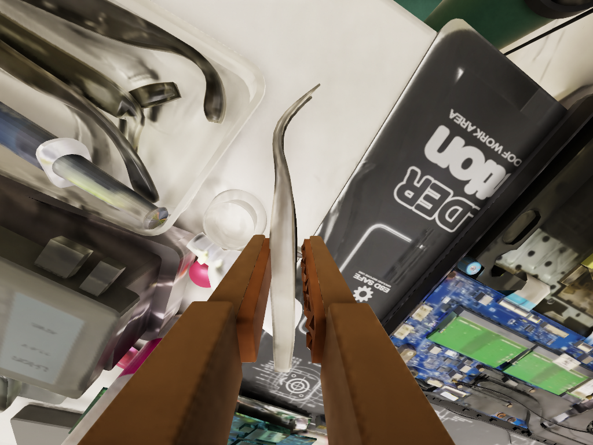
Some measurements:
### Along the approach axis only, how far from the fingertips to the memory module at [482, 346]? Roughly is fine. Tell me briefly.
Something like 3 centimeters.

### In the wrist-mounted camera's picture, how far above or below the tool's aim does the memory module at [482, 346] appear? Roughly is fine. Tell me briefly.
About 10 centimeters down.

### What offset, measured in the gripper's frame, separates the fingertips from the black printed repair mat at [478, 107]? Roughly is fine. Answer in a sentence.
10 centimeters right, 6 centimeters up and 5 centimeters forward to get there.

### the move, not forward, that aims the claw at the thermal paste syringe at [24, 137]? Roughly is fine. Reply in plain English.
12 centimeters left and 4 centimeters up in the gripper's own frame.

### what sideways move puts the gripper in line with the memory module at [482, 346]? Roughly is fine. Tell me briefly.
Something like 15 centimeters right.

